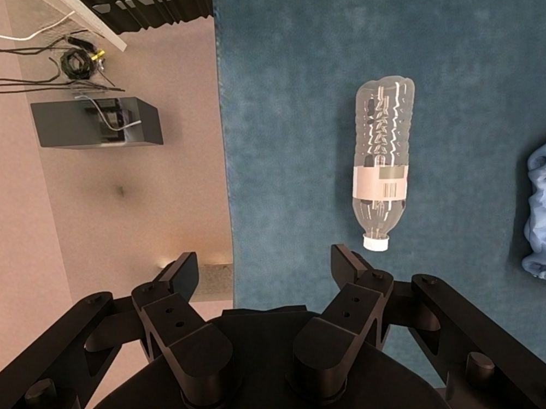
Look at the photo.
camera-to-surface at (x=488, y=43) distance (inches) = 12.1
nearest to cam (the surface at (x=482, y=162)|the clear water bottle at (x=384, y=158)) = clear water bottle at (x=384, y=158)
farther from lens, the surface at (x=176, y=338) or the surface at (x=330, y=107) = surface at (x=330, y=107)
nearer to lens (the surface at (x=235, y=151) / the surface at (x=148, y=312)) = surface at (x=148, y=312)
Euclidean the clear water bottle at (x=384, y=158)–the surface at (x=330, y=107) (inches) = 4.1
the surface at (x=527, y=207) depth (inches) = 13.9
